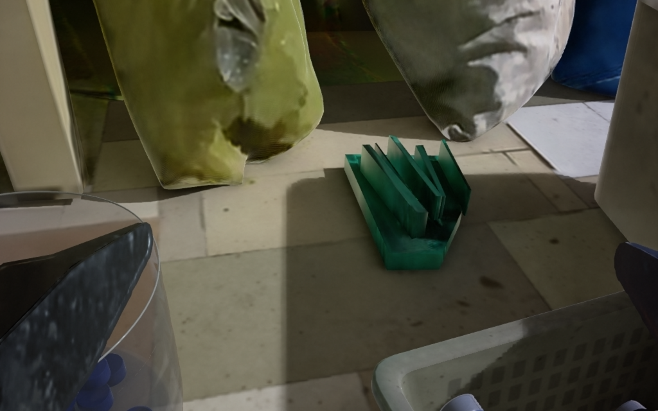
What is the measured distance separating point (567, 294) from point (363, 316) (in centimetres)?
24.6

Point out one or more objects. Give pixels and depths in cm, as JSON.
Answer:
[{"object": "green slatted rack", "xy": [397, 213], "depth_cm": 72.5}]

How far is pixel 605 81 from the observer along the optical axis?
3.613ft

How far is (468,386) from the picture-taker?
16.90 inches

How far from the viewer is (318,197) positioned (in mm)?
813

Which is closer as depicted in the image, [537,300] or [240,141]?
[537,300]

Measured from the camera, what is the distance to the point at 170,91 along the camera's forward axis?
2.352 feet

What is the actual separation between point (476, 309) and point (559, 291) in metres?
0.110

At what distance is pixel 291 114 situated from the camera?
81.2cm

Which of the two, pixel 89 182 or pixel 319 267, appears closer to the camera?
pixel 319 267

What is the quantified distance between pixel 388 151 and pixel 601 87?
1.791 feet

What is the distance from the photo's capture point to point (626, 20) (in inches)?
40.21

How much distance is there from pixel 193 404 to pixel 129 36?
0.464 m

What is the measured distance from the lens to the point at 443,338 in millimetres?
606

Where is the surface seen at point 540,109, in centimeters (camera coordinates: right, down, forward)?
(39.9, -18.1, 106.6)

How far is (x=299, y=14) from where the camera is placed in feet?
2.824

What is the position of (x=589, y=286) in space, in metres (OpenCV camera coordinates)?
(0.313, 0.097, 0.679)

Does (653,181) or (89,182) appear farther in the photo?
(89,182)
